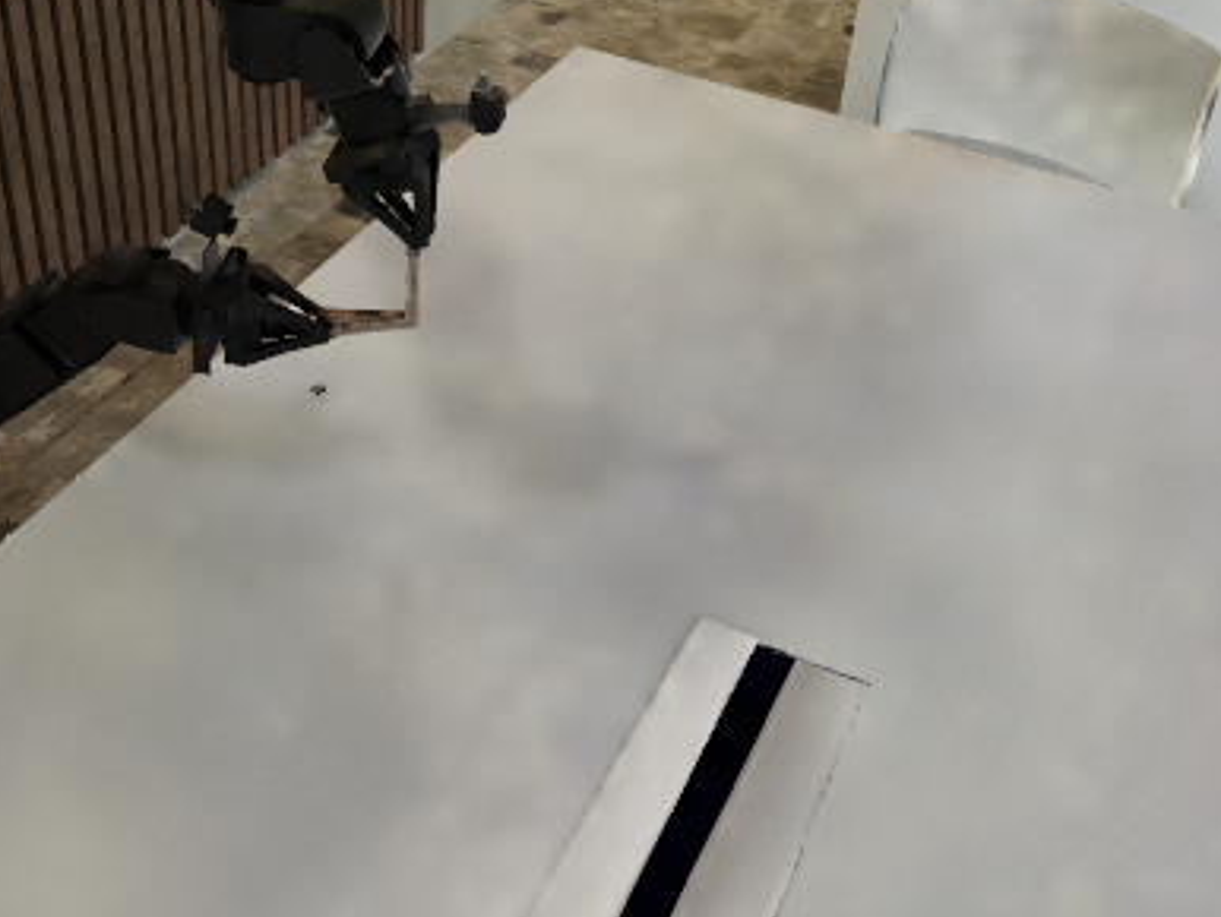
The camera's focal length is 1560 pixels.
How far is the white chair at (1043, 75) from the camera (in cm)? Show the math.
True size: about 47.7 cm
Opposite edges: (892, 35), (1208, 120)
Size in pixels = sqrt((1208 - 892)^2 + (120 - 35)^2) = 327 px
Depth = focal length * true size / size in pixels = 1560 * 47.7 / 327 = 227.6 cm
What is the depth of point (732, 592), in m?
1.279
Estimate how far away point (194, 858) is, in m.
1.035
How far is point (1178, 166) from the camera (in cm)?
224.2
